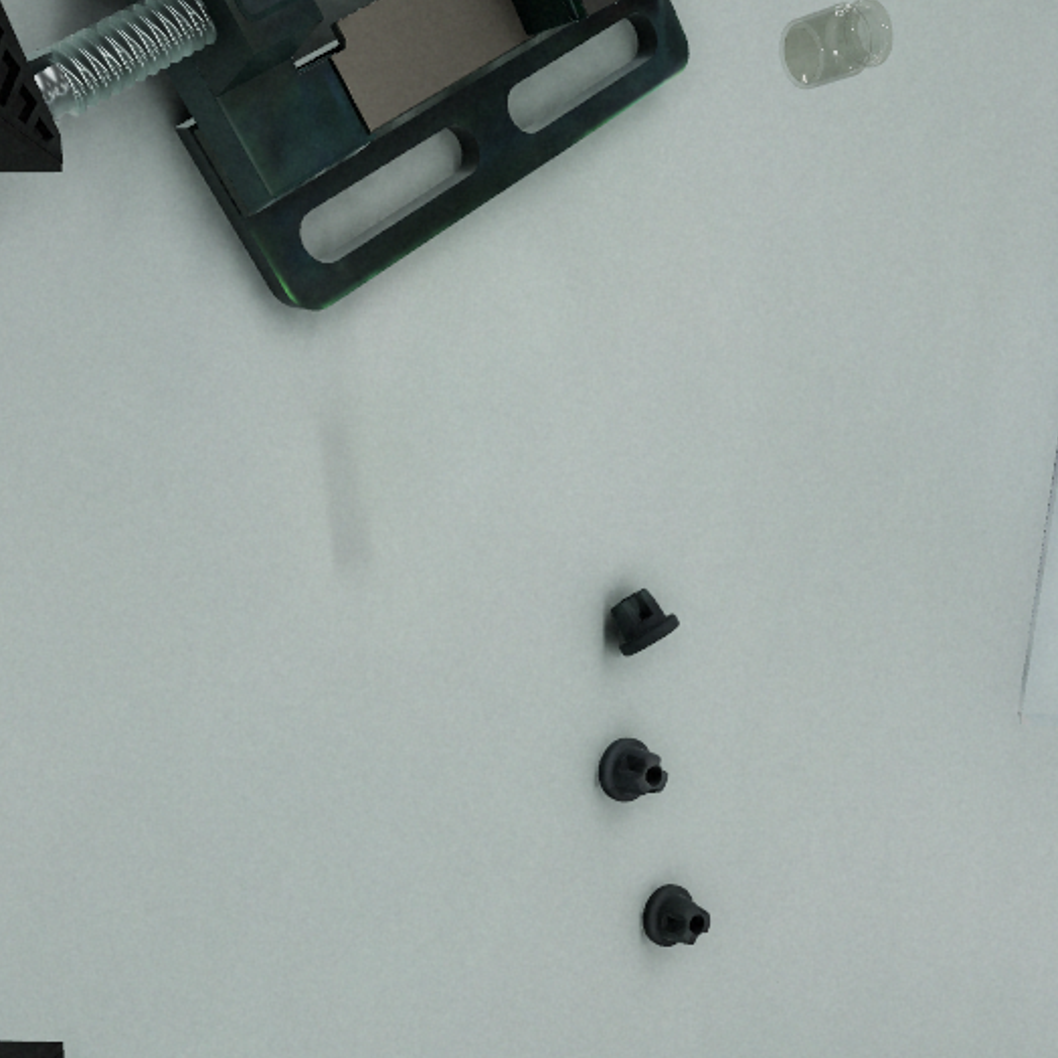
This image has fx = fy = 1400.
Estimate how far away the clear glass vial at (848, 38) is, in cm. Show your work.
Actual size ≈ 3.5 cm
Opposite edges: (781, 59), (892, 26)
Apparent size = sqrt((892 - 781)^2 + (59 - 26)^2) = 116 px
Depth = focal length * actual size / apparent size = 1400 * 3.5 / 116 = 42.2 cm
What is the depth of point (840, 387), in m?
0.47
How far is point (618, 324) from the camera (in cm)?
41.1
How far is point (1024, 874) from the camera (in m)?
0.57
